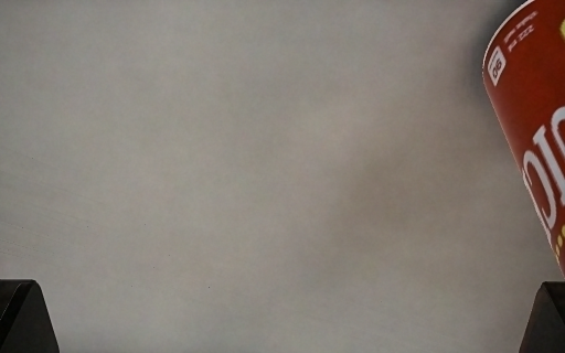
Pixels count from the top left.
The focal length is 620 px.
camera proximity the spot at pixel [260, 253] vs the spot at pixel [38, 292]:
spot at pixel [38, 292]
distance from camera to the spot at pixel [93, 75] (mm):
226
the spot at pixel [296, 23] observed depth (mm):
212
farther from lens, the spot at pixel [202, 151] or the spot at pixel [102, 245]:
spot at pixel [102, 245]
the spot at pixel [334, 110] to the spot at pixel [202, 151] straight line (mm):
57
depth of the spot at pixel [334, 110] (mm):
240
